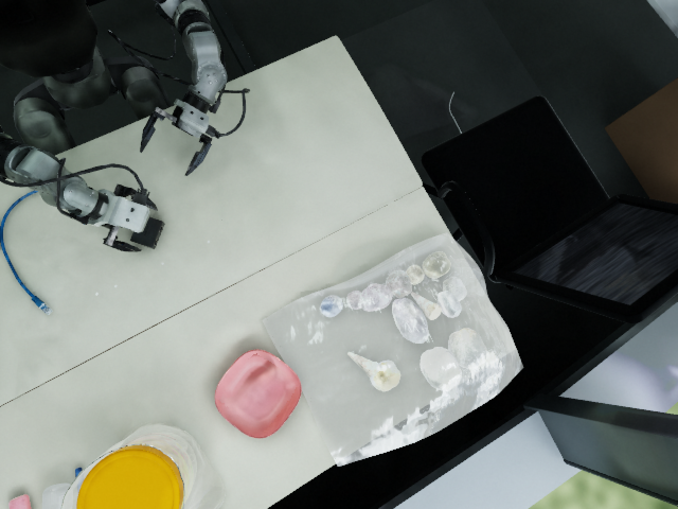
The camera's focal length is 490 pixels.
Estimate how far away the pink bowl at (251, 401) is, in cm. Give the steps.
Real size ≈ 14.2 cm
Opposite edges: (233, 426), (282, 361)
Apparent size = √((282 − 233)² + (426 − 361)²) = 81 px
Distance = focal length × real size / apparent size = 490 × 14.2 / 81 = 85.9 cm
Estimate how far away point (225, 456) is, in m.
0.899
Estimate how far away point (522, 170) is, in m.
1.460
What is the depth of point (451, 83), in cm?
197.1
